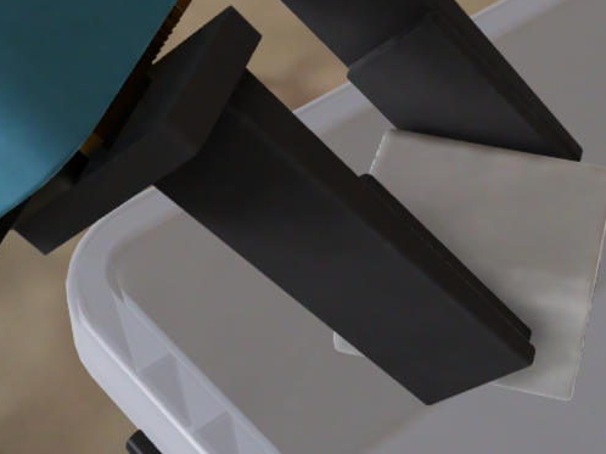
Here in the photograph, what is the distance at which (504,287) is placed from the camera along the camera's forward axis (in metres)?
0.215

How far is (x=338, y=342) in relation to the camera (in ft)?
0.758

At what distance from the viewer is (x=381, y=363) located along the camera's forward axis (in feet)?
0.717

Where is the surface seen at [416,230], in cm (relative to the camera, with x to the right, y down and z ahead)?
(1.8, 0.1, 20.3)

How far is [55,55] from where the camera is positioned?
0.149 m

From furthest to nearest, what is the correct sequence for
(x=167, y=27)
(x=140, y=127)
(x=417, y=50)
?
(x=417, y=50) > (x=167, y=27) > (x=140, y=127)

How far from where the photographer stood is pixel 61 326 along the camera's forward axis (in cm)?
45.8

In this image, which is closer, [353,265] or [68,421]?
[353,265]

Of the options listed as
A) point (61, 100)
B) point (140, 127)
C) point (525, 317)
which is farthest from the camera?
point (525, 317)

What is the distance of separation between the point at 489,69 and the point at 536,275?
0.043 meters

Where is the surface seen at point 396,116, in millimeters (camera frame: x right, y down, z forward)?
(18, -21, 247)

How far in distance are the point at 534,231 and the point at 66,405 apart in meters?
0.249

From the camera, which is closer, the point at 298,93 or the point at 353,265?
the point at 353,265

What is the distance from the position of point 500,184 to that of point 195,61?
76 mm

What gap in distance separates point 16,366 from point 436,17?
0.857ft

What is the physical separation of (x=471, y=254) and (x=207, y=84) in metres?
0.066

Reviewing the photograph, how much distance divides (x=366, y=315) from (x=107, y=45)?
74mm

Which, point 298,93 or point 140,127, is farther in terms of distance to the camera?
point 298,93

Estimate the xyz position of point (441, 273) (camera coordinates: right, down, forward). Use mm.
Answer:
(21, 7, 202)

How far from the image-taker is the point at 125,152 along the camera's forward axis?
0.170 metres

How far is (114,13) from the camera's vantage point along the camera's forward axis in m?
0.158

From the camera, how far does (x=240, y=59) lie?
178mm

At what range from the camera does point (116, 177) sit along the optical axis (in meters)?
0.173
